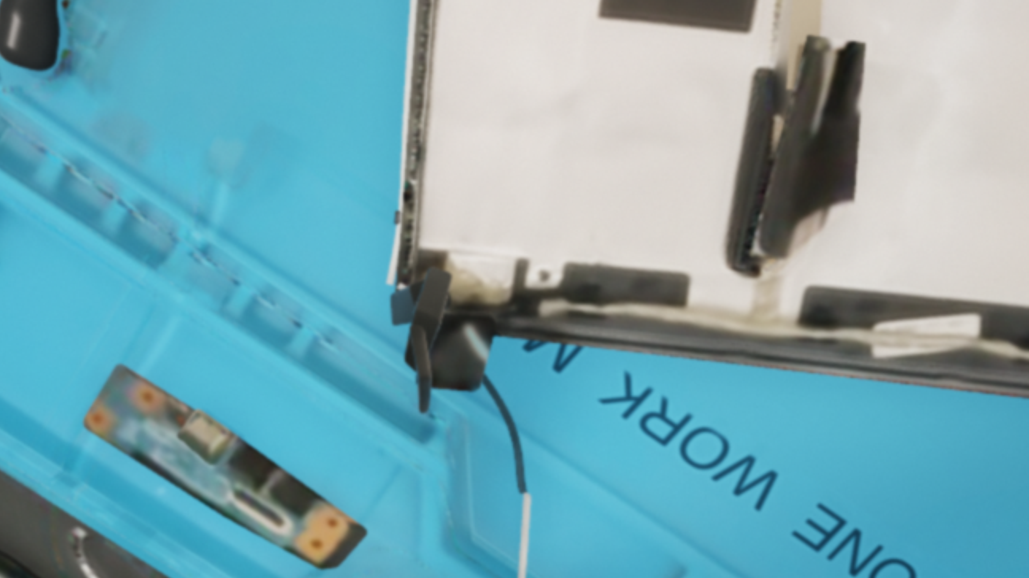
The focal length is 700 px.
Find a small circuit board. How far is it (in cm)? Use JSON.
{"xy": [289, 526], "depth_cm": 19.1}
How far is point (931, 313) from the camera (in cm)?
17.1
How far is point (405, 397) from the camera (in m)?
0.185
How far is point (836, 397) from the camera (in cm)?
17.9
